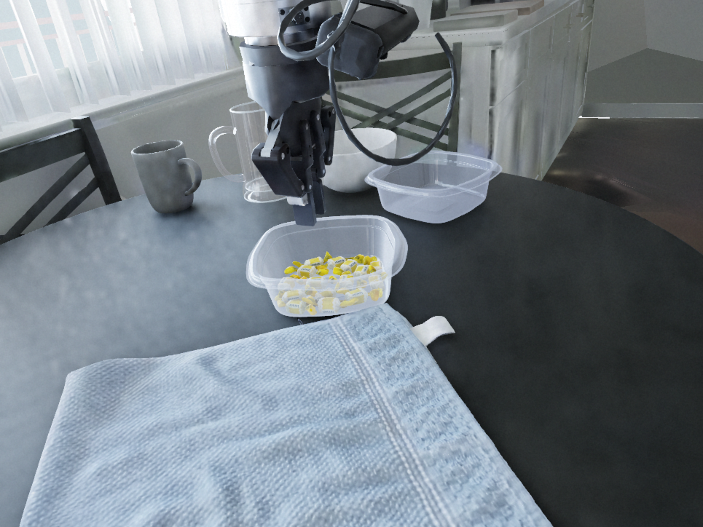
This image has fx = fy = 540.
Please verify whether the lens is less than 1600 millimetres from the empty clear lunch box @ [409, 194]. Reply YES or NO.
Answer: YES
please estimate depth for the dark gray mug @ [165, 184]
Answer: The depth of the dark gray mug @ [165, 184] is 899 millimetres.
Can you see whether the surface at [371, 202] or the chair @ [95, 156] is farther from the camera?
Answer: In this photo, of the surface at [371, 202] and the chair @ [95, 156], the more distant one is the chair @ [95, 156].
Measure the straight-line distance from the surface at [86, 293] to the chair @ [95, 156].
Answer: The vector from the surface at [86, 293] to the chair @ [95, 156] has a length of 486 millimetres.
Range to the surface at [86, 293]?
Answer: Looking through the camera, the surface at [86, 293] is about 698 millimetres away.
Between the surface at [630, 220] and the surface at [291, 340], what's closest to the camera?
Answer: Comparing the surface at [630, 220] and the surface at [291, 340], the smaller distance from the camera belongs to the surface at [291, 340].
